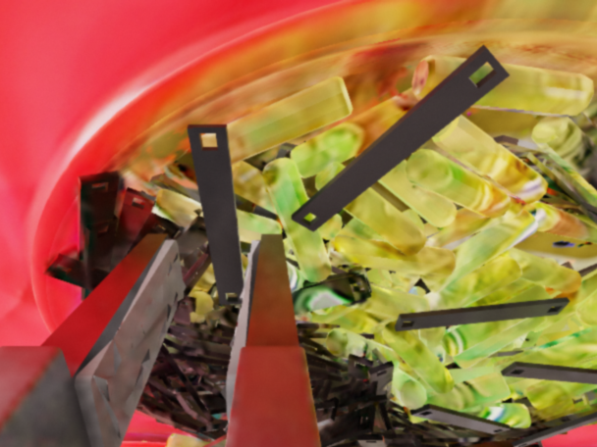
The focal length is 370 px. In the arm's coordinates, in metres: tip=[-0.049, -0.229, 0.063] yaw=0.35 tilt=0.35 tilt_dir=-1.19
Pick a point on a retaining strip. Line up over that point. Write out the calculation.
Retaining strip: pixel (217, 198)
Where the gripper would land: (221, 235)
Error right in the image ≈ 0.000 m
Error up in the image ≈ 0.012 m
Image right, in the arm's axes = (cos(yaw), sin(yaw)) = (cos(0.35), sin(0.35)) = (0.939, 0.343)
Image up, in the arm's axes = (-sin(yaw), cos(yaw)) = (-0.343, 0.939)
Move = error right · image right + error up · image up = 0.000 · (0.939, 0.343) + 0.012 · (-0.343, 0.939) = (-0.004, 0.011) m
New position = tip + move = (-0.049, -0.229) + (-0.004, 0.011) = (-0.053, -0.218) m
Length of the move = √((-0.004)² + 0.011²) = 0.012 m
Lined up to begin with (within 0.02 m)? 0.012 < 0.02, so yes
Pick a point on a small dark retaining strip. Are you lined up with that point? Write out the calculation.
Small dark retaining strip: pixel (588, 418)
Where the gripper would land: (221, 235)
Error right in the image ≈ 0.129 m
Error up in the image ≈ -0.083 m
Image right, in the arm's axes = (cos(yaw), sin(yaw)) = (cos(0.35), sin(0.35)) = (0.939, 0.343)
Image up, in the arm's axes = (-sin(yaw), cos(yaw)) = (-0.343, 0.939)
Move = error right · image right + error up · image up = 0.129 · (0.939, 0.343) + (-0.083) · (-0.343, 0.939) = (0.150, -0.034) m
New position = tip + move = (-0.049, -0.229) + (0.150, -0.034) = (0.101, -0.263) m
Length of the move = √(0.150² + (-0.034)²) = 0.154 m
Lined up (within 0.02 m)? 0.154 ≥ 0.02, so no
